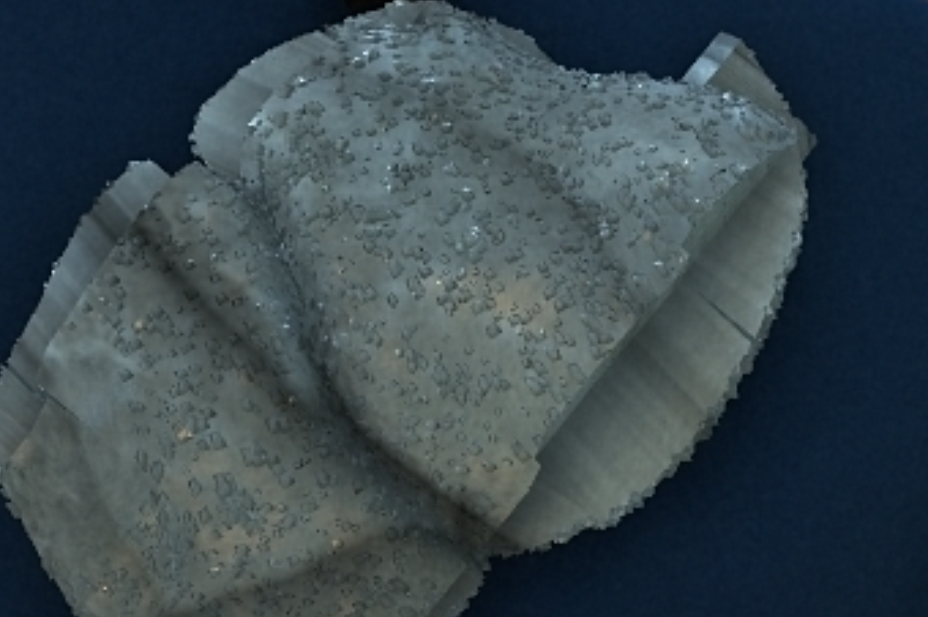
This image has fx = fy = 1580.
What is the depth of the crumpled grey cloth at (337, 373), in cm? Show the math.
Actual span ≈ 16.4 cm
Endpoints: (65, 599), (739, 41)
Span in the image = √((739 - 65)² + (599 - 41)²) = 875 px
Distance = focal length · actual span / span in the image = 1580 · 16.4 / 875 = 29.6 cm
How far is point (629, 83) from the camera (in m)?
0.304
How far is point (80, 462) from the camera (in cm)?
26.6
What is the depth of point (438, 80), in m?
0.292
